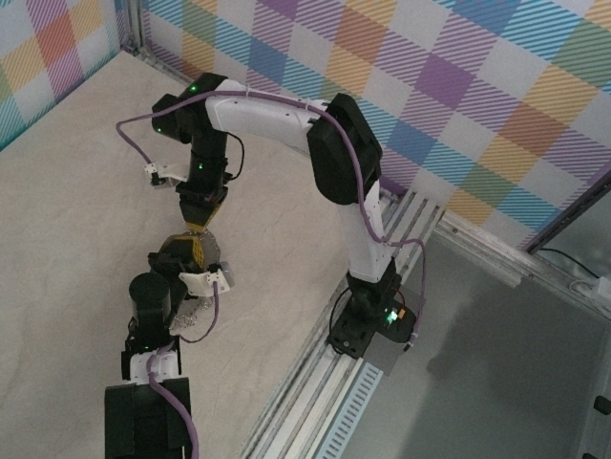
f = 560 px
**Question:** What's the distance to the spot at [87, 202] from the camera position?
**Answer:** Approximately 1078 millimeters.

**Question:** Give me the range from the camera to the spot at [1, 99].
**Answer:** Approximately 1058 millimeters.

**Question:** Compute the depth of the spot at [63, 295] in camera coordinates.
**Answer:** Approximately 982 millimeters.

